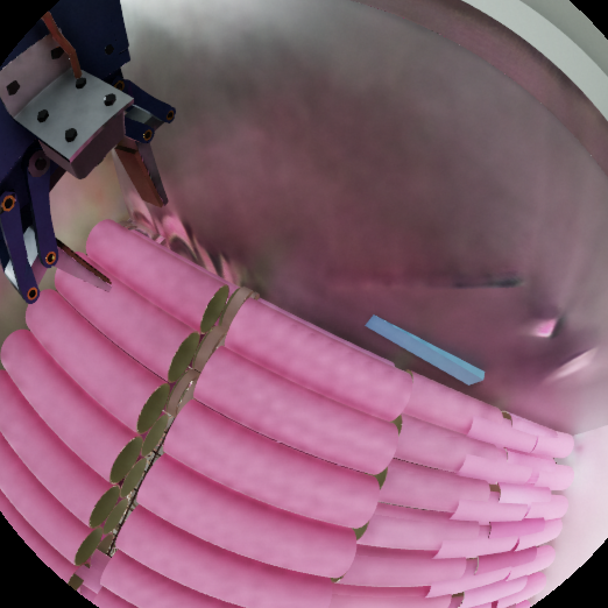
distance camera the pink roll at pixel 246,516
about 147mm
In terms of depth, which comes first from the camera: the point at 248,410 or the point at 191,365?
the point at 248,410
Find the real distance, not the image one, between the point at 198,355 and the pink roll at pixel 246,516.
about 151mm
